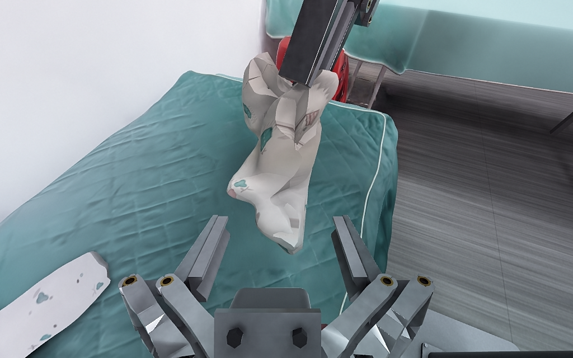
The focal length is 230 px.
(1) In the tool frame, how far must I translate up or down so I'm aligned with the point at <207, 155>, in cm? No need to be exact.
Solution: The up/down move of the end effector in its own frame that lines it up with the point at <207, 155> is 3 centimetres down.
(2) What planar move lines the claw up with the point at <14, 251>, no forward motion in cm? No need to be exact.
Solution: Just 41 centimetres to the left and 13 centimetres down.
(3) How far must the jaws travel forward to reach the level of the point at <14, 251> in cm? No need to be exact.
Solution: Looks like 11 centimetres.
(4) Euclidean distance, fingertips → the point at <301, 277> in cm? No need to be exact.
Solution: 18 centimetres, roughly.
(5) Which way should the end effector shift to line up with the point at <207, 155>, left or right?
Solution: I'm going with left.
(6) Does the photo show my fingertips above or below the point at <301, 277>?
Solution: The fingertips appear above the point at <301, 277> in the photo.
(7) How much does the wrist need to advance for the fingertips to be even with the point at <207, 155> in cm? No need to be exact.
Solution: I'd say 28 centimetres.
